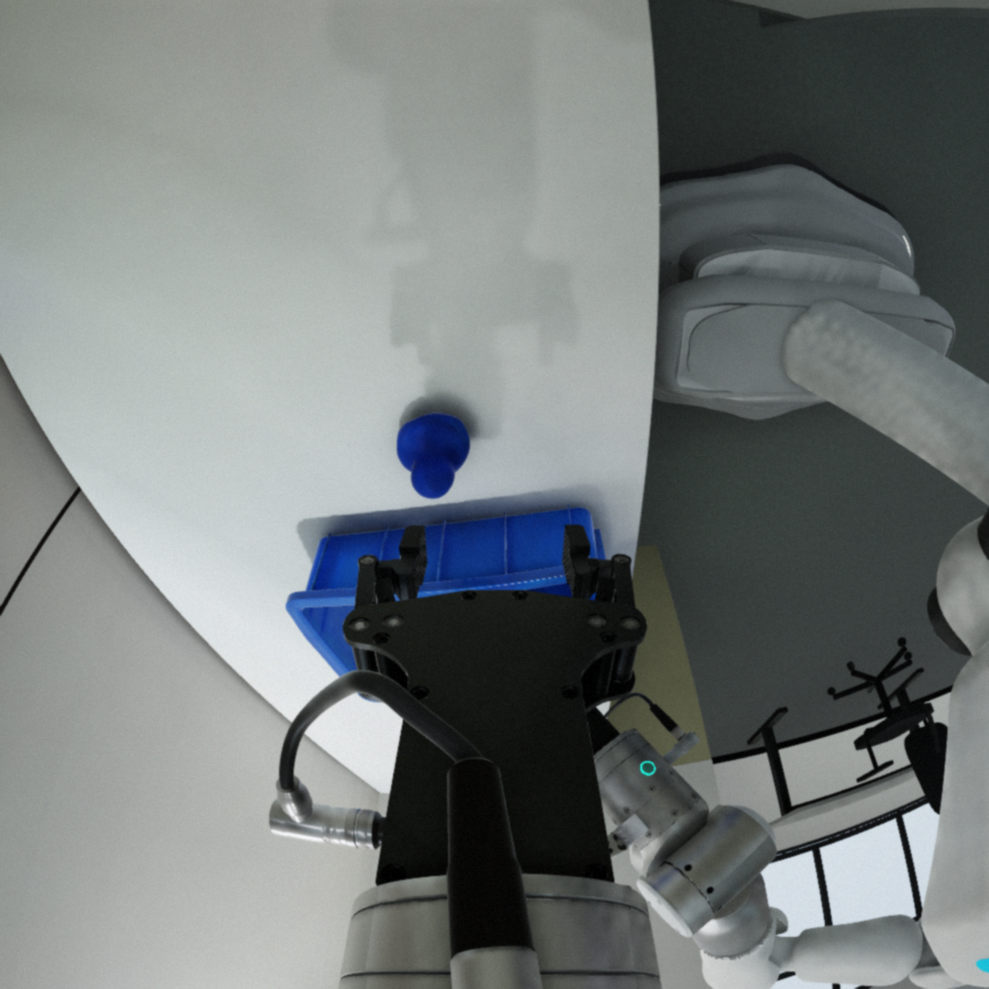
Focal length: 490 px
The left/right displacement of point (335, 147) relative to the tool tip is 3 in left.
The left/right displacement of point (266, 474) relative to the tool tip is 7 in left.
Point (335, 147) lies ahead of the gripper tips, along the gripper axis, by 3 in.
Measured at the fingertips, my distance to point (569, 23) is 10 in.
The approach depth from the fingertips to point (266, 474) is about 6 in.
In the wrist camera frame, the gripper points at point (335, 147) by going up.
